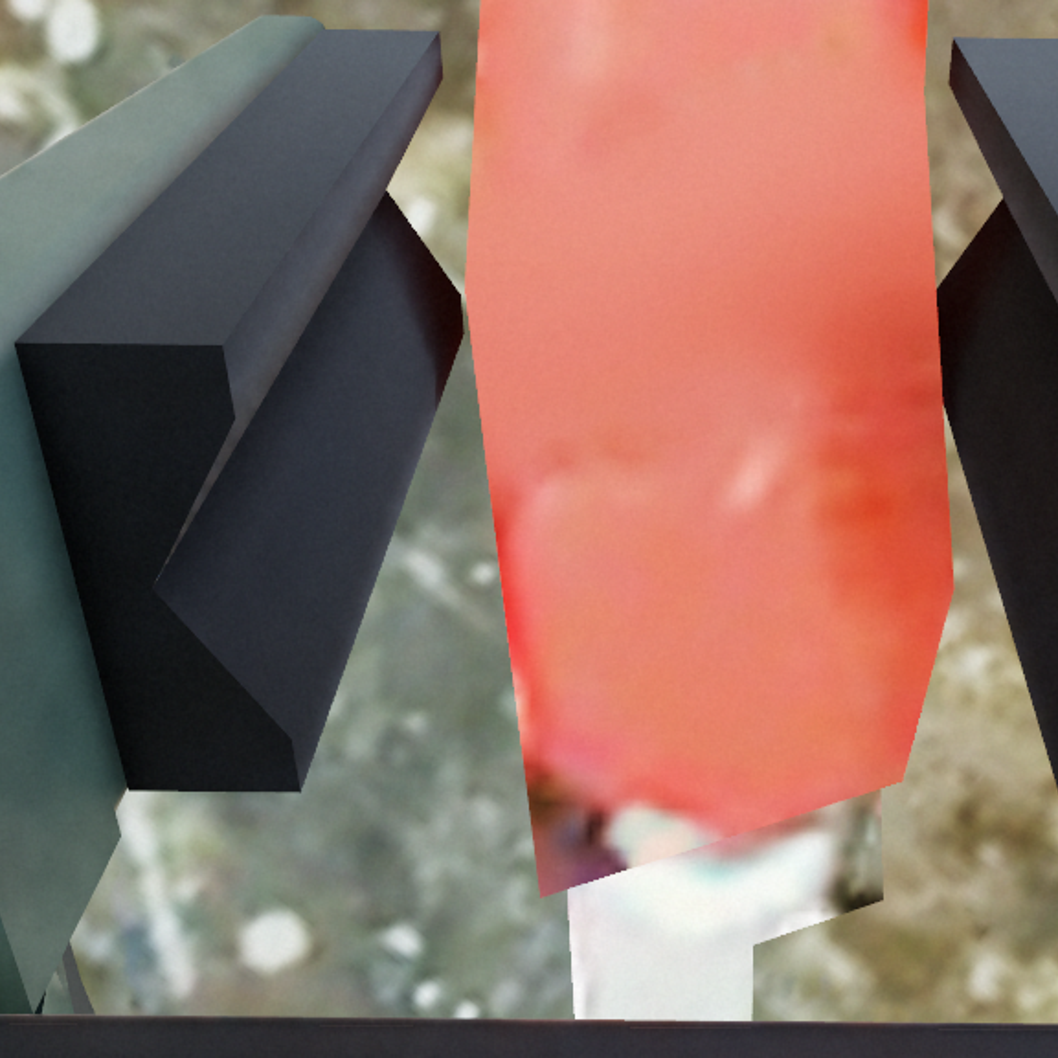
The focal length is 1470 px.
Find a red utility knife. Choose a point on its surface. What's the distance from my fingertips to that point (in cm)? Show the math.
Where the fingertips would meet: pixel (695, 194), depth: about 10.0 cm
Red utility knife: pixel (664, 746), depth: about 9.4 cm
Forward = object depth - fingertip depth = 9.4 - 10.0 = -0.6 cm
Right of the fingertips: about -0.2 cm
Down from the fingertips: about 3.7 cm
Distance = sqrt(forward^2 + right^2 + down^2) = sqrt((-0.6)^2 + (-0.2)^2 + 3.7^2) = 3.8 cm
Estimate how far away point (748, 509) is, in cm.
9.4
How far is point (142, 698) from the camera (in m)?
0.061
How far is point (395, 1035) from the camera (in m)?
0.026
